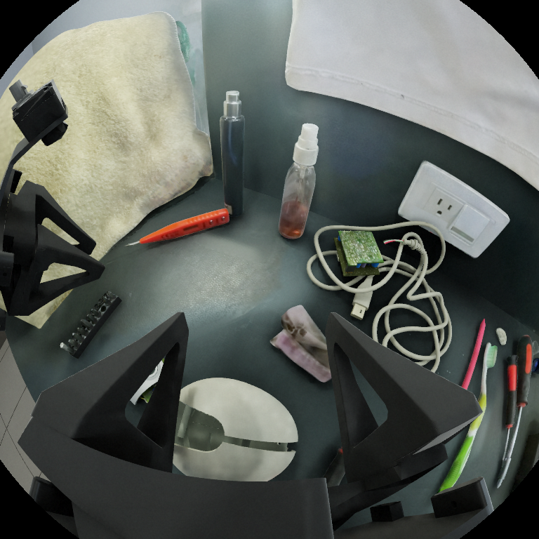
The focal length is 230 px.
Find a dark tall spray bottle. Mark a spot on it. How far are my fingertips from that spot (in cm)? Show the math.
Where the fingertips would meet: at (256, 323), depth ~ 10.7 cm
Dark tall spray bottle: at (229, 160), depth ~ 22.0 cm
Forward = object depth - fingertip depth = 22.0 - 10.7 = 11.3 cm
Right of the fingertips ~ -3.6 cm
Down from the fingertips ~ -14.2 cm
Distance = sqrt(forward**2 + right**2 + down**2) = sqrt(11.3**2 + (-3.6)**2 + (-14.2)**2) = 18.5 cm
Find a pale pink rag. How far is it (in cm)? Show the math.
Pixel: (311, 343)
Edges: (294, 362), (320, 330)
Apparent size = sqrt((320 - 294)**2 + (362 - 330)**2) = 41 px
Actual size ~ 3.5 cm
Depth = focal length * actual size / apparent size = 230 * 3.5 / 41 = 19.6 cm
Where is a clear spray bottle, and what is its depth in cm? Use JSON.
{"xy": [290, 221], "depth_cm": 24.3}
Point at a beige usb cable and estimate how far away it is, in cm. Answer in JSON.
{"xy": [360, 309], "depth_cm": 20.7}
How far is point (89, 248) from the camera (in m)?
0.160
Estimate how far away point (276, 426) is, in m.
0.113
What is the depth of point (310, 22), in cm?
10.5
